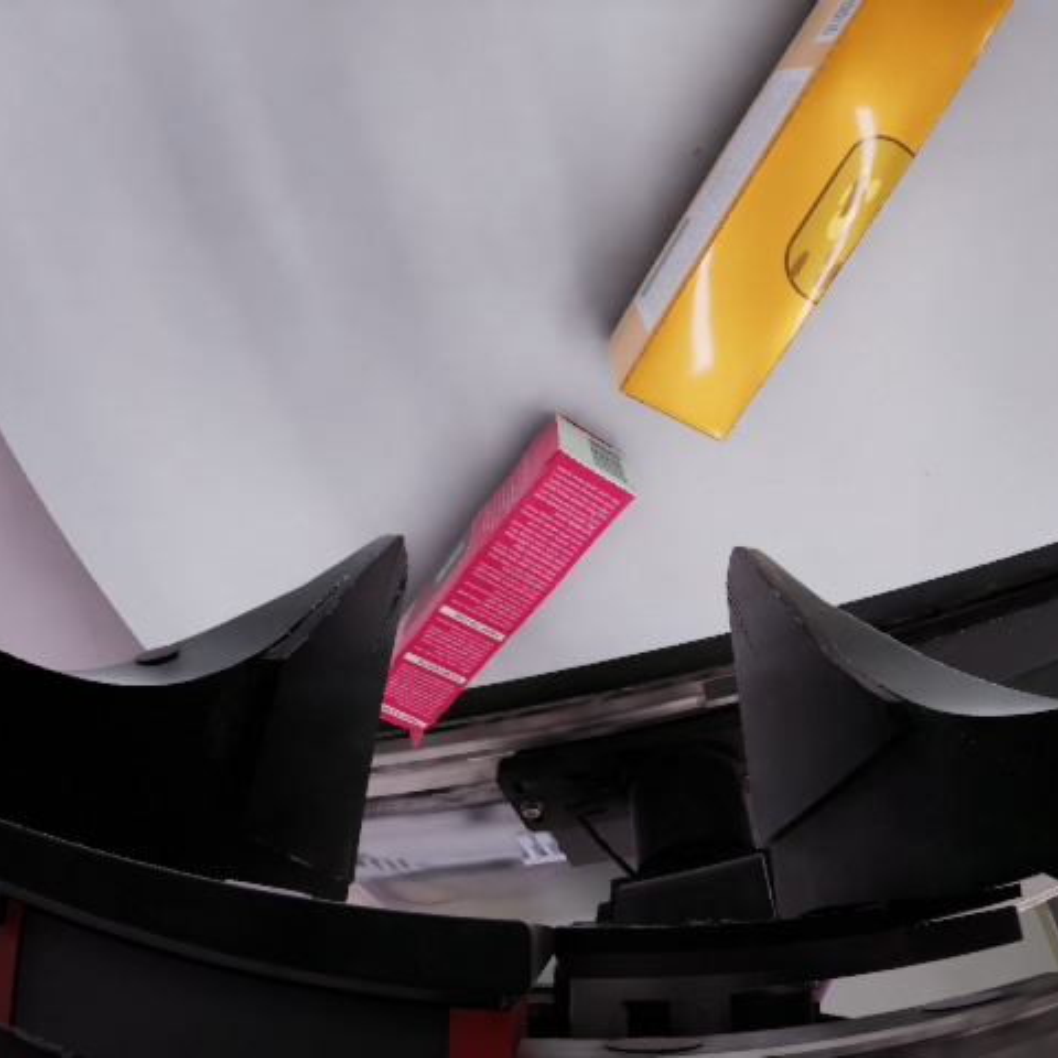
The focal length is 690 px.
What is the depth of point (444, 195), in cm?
20.7
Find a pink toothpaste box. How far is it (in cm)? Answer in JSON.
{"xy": [428, 666], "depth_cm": 28.7}
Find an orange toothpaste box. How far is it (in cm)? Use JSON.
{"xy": [754, 252], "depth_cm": 18.3}
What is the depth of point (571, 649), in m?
0.329
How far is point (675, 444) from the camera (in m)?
0.268
